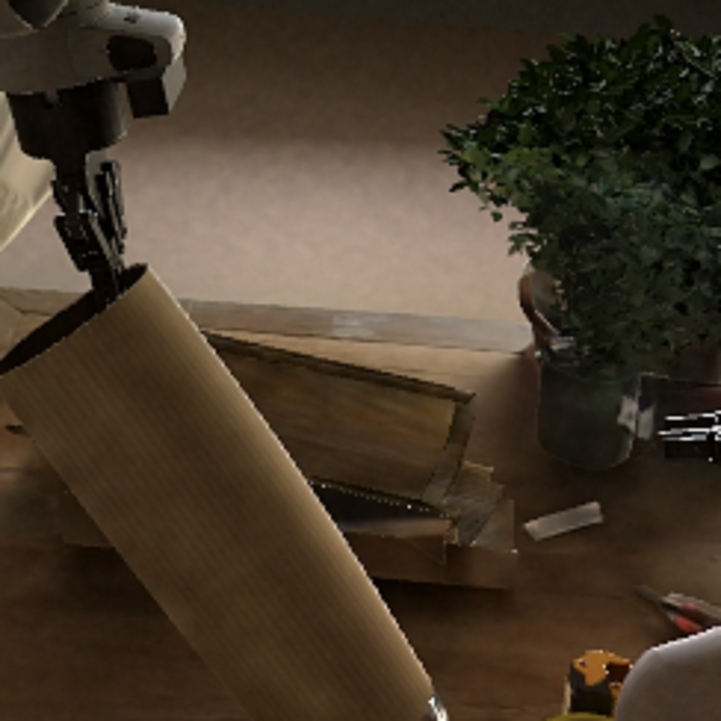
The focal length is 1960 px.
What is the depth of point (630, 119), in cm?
190.0
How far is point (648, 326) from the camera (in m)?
1.911
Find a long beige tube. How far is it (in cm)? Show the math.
Location: (279, 583)
Edge pixels: (162, 609), (315, 494)
Span in the image = √((315 − 162)² + (609 − 494)²) = 191 px
Actual span ≈ 13.8 cm
Distance = focal length × actual span / span in the image = 1960 × 13.8 / 191 = 141.6 cm
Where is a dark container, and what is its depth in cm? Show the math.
Location: (601, 406)
Edge pixels: (538, 398), (635, 412)
Span in the image = √((635 − 538)² + (412 − 398)²) = 98 px
Actual span ≈ 9.8 cm
Distance = focal length × actual span / span in the image = 1960 × 9.8 / 98 = 196.0 cm
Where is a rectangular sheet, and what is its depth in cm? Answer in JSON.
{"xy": [438, 491], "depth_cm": 188.6}
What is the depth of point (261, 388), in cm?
196.7
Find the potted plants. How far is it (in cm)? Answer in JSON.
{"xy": [684, 291], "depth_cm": 190.1}
